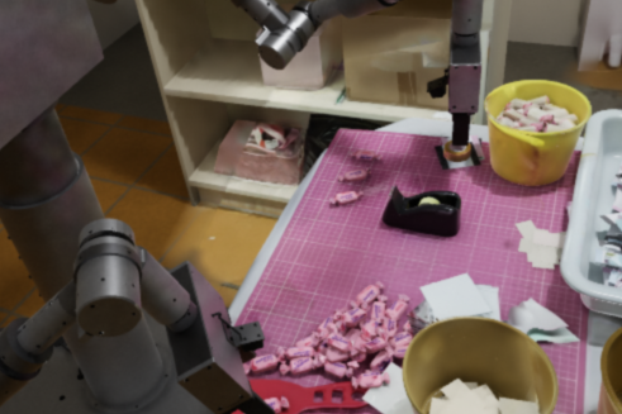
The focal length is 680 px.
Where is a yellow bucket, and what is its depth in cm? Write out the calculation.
Location: (540, 153)
Endpoints: (537, 80), (537, 186)
Size in the image = 186 - 80 = 106 px
Actual size ≈ 18.0 cm
Depth = focal length × actual size / size in the image = 680 × 18.0 / 106 = 115.5 cm
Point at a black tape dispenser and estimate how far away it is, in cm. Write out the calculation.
Location: (422, 207)
Endpoints: (386, 204), (460, 216)
Size in the image = √((460 - 386)² + (216 - 204)²) = 75 px
Actual size ≈ 11.2 cm
Depth = focal length × actual size / size in the image = 680 × 11.2 / 75 = 101.5 cm
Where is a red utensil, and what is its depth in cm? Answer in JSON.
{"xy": [305, 403], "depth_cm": 85.9}
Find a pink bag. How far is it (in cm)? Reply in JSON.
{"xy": [272, 143], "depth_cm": 213.0}
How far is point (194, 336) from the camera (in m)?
0.698
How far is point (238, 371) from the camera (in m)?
0.723
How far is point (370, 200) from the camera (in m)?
1.139
